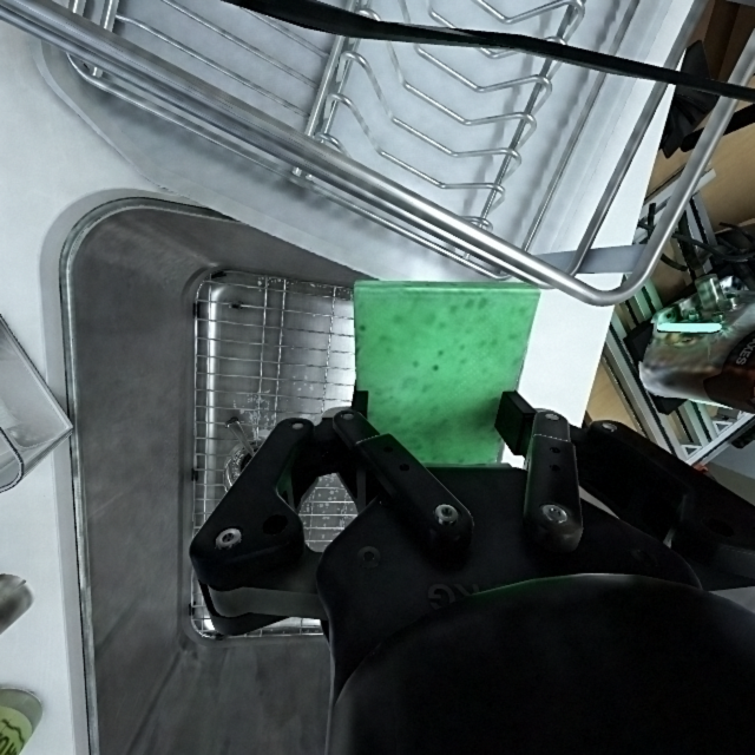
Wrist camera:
In the tool frame, where vertically is the metal dish rack @ <276, 135> compared with the gripper's line of pointing? Use centimetres. Number only. Count down as positive.
-11.6

State the lateral offset of the metal dish rack @ <276, 135> with respect to the gripper tips. Use centimetres. Number only. Count left as positive.
6.9

How far away from the viewer does the metal dish rack @ <276, 135> sit? Use centimetres. Number only.
13.0

